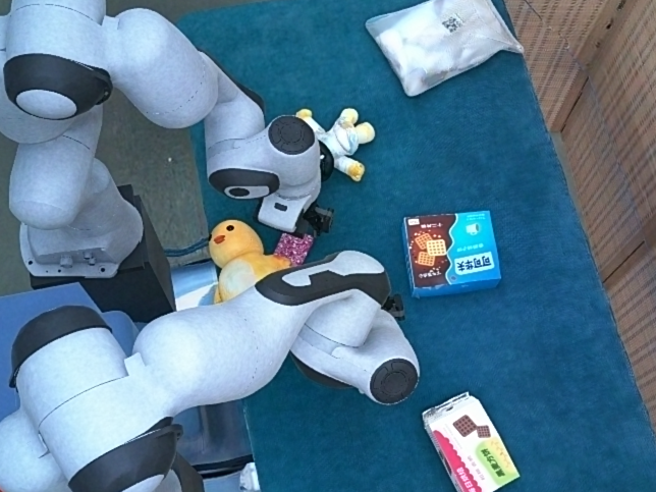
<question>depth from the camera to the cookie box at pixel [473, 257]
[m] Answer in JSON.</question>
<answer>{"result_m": 1.66}</answer>
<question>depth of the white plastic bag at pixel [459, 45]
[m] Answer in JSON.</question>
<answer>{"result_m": 1.84}</answer>
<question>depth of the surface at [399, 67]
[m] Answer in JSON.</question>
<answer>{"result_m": 1.84}</answer>
